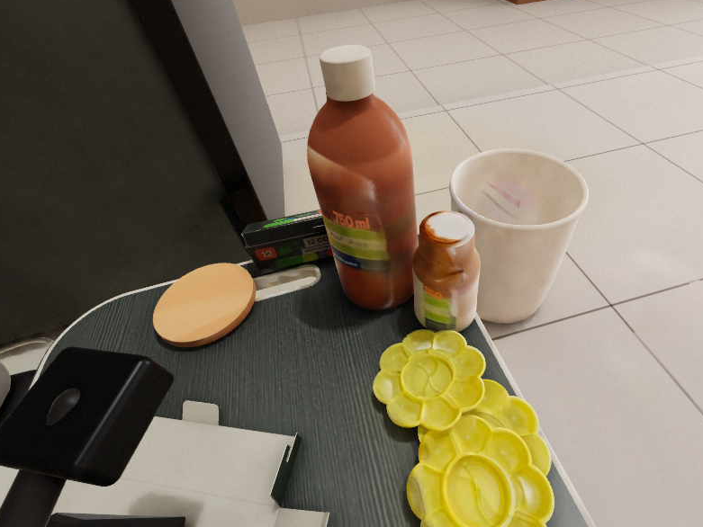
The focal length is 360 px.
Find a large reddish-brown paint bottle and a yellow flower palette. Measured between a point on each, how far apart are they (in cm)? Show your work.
Large reddish-brown paint bottle: at (370, 198), depth ≈ 23.6 cm
Yellow flower palette: at (408, 373), depth ≈ 27.5 cm
Gap in the image plane ≈ 13.2 cm
Depth gap = 27.5 - 23.6 = 3.9 cm
Distance = sqrt(gap in the image plane^2 + depth gap^2) = sqrt(13.2^2 + 3.9^2) = 13.8 cm
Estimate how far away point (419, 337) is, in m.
0.299
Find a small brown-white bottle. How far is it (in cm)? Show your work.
Pixel: (440, 274)
Edges: (412, 271), (479, 271)
Span in the image = 479 - 412 = 67 px
True span ≈ 5.0 cm
Depth = focal length * true span / span in the image = 360 * 5.0 / 67 = 26.9 cm
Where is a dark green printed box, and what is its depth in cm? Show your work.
Pixel: (299, 243)
Edges: (281, 217), (292, 266)
Span in the image = sqrt((292 - 281)^2 + (266 - 217)^2) = 50 px
True span ≈ 5.2 cm
Depth = focal length * true span / span in the image = 360 * 5.2 / 50 = 37.4 cm
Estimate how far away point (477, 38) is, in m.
1.675
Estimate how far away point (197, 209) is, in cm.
55.0
